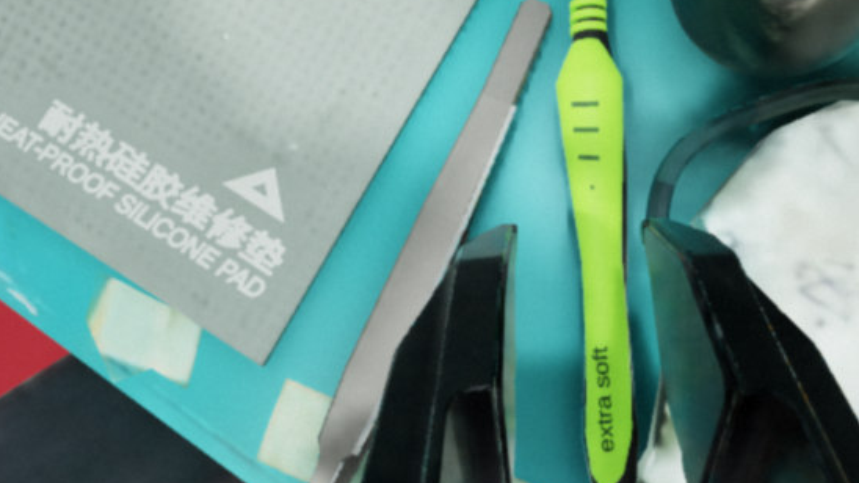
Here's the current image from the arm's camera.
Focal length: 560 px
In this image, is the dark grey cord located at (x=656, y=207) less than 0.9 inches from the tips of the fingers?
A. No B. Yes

A. No

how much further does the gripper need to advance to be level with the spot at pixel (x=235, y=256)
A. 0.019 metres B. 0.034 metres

B. 0.034 metres

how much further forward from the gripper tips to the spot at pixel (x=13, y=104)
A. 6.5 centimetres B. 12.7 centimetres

A. 6.5 centimetres

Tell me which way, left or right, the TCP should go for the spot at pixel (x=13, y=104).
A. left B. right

A. left

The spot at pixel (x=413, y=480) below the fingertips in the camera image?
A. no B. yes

B. yes

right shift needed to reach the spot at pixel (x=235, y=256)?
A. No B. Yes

A. No

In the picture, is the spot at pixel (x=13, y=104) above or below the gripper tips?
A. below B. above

B. above

